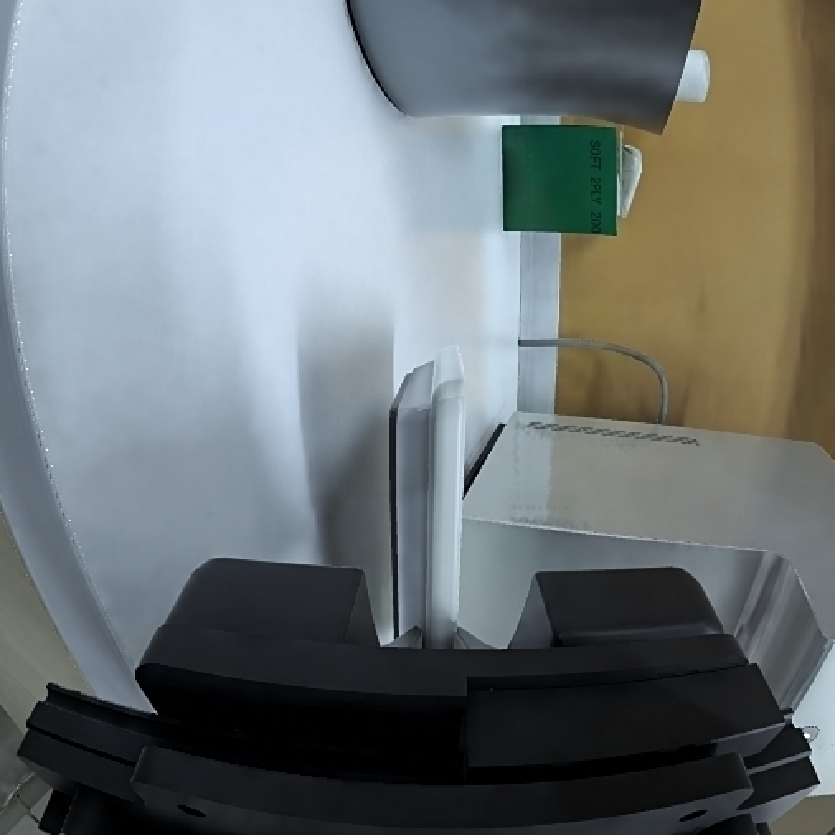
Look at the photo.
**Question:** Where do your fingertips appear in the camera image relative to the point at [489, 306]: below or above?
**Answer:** Below.

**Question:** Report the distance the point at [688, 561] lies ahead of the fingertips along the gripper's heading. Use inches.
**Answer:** 4.8 in.

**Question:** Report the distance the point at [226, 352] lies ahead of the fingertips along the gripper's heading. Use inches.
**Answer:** 0.9 in.

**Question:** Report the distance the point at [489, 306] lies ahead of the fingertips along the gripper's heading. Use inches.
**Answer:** 13.8 in.

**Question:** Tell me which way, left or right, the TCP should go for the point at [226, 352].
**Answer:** Left.

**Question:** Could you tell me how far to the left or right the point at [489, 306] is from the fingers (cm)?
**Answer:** 4.5 cm to the right.

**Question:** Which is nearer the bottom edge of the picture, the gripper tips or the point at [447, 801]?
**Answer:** The point at [447, 801].

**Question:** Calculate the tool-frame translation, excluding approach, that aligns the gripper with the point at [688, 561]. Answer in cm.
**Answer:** 16.9 cm to the right; 8.6 cm down.

